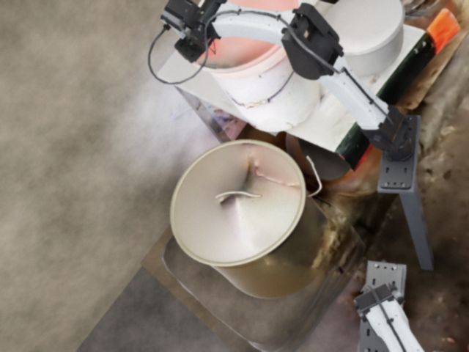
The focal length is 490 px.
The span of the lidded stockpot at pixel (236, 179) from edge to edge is 0.45 m.
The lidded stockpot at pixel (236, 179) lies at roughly 1.56 m from the camera.
